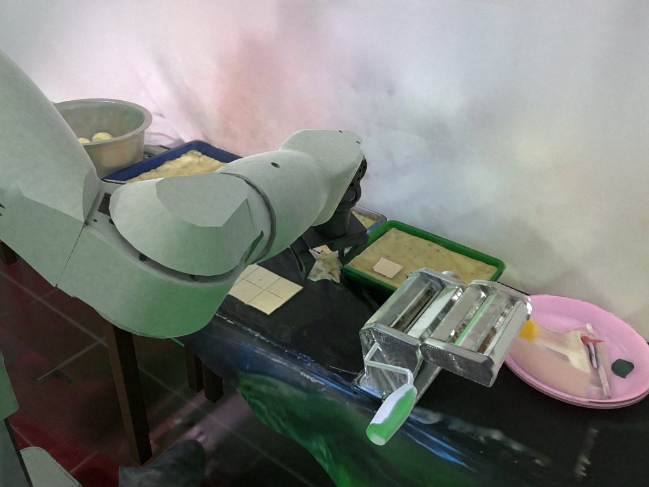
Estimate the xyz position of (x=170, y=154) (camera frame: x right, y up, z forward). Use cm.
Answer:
(-39.1, 22.6, 147.7)

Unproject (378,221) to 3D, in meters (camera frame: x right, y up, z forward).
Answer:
(0.117, 0.047, 1.250)

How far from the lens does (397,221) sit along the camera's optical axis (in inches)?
49.20

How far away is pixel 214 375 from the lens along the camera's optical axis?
190.8 centimetres

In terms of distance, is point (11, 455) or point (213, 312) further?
point (11, 455)

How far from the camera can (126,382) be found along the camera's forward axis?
156.5 cm

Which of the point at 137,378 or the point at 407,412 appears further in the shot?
the point at 137,378

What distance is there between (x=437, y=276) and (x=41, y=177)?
668mm

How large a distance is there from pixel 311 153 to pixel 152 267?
0.332 metres

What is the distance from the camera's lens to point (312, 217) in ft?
2.069

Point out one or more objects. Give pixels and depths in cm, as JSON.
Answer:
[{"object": "pasta machine crank", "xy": [397, 409], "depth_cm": 66.4}, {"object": "silver pasta machine", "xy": [429, 306], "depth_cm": 89.7}, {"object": "pink container", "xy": [571, 370], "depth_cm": 92.0}]

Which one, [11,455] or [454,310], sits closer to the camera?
[454,310]

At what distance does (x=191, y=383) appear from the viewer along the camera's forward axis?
200.2cm

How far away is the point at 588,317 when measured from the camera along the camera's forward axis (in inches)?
41.12

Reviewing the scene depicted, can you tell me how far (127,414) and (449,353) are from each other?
1.175 metres

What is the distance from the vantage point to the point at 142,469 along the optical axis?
5.557 ft

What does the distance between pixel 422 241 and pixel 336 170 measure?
0.560 m

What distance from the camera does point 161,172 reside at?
4.725 ft
